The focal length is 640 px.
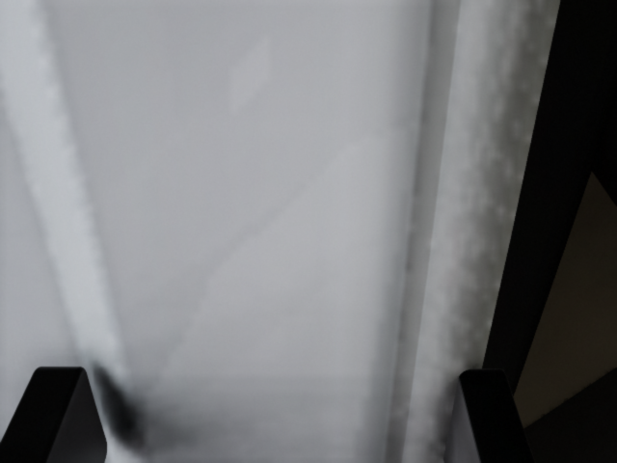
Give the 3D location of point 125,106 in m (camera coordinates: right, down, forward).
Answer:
(-0.020, -0.014, 0.069)

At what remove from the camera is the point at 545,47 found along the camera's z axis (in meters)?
0.070

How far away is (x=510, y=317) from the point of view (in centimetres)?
53.5

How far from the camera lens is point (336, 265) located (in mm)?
80

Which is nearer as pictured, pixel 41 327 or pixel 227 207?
pixel 227 207

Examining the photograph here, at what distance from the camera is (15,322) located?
0.325 ft

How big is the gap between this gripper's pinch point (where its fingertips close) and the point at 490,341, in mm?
479

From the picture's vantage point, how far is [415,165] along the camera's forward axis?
71mm

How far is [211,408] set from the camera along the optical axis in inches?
3.79

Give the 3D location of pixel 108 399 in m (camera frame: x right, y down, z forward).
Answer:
(-0.032, 0.027, 0.102)

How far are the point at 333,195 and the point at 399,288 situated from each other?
0.054 feet

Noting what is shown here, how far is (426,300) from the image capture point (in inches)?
3.31

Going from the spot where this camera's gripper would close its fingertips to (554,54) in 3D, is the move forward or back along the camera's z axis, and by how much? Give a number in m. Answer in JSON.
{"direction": "forward", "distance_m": 0.300}

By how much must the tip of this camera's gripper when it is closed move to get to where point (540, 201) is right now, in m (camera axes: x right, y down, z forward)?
(0.177, -0.048, 0.363)

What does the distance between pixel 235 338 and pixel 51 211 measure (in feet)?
0.097

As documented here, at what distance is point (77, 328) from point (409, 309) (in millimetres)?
50

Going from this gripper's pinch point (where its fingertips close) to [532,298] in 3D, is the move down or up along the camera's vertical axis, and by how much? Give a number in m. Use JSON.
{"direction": "down", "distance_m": 0.029}

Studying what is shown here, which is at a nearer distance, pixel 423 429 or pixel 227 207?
pixel 227 207

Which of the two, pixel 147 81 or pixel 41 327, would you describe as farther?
pixel 41 327

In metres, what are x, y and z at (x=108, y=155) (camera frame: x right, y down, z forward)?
(-0.023, -0.009, 0.072)

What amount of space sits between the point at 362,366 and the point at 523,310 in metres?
0.475

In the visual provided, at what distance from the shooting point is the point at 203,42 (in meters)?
0.064

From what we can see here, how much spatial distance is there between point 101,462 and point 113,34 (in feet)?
0.235

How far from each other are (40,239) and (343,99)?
0.048 m

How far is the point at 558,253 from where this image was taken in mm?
502
